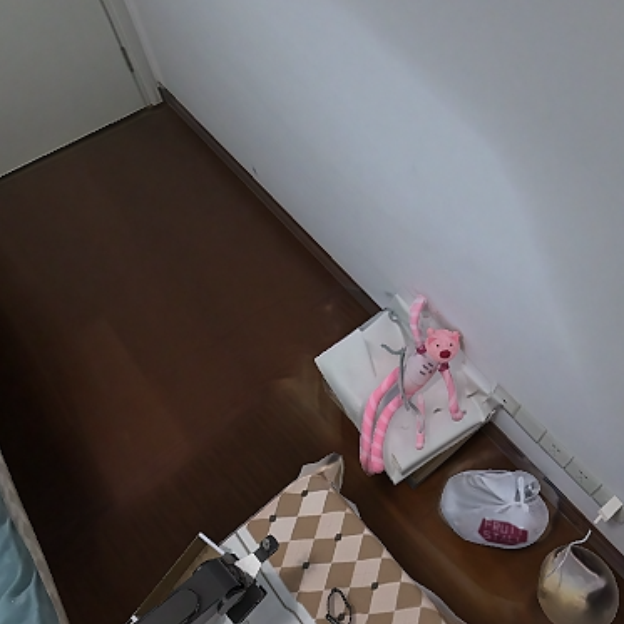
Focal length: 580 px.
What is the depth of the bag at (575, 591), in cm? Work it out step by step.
Real size: about 19.7 cm
Endpoints: (549, 618), (604, 563)
Size in the image = sqrt((604 - 549)^2 + (618 - 563)^2) = 78 px
Depth = focal length * real size / size in the image = 580 * 19.7 / 78 = 146.5 cm
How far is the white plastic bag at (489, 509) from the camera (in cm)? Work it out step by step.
Real size: about 28.0 cm
Endpoints: (441, 509), (547, 509)
Size in the image = 547 - 441 = 106 px
Depth = focal length * real size / size in the image = 580 * 28.0 / 106 = 153.2 cm
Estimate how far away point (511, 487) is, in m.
1.522
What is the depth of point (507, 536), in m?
1.493
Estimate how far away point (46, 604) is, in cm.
110.9
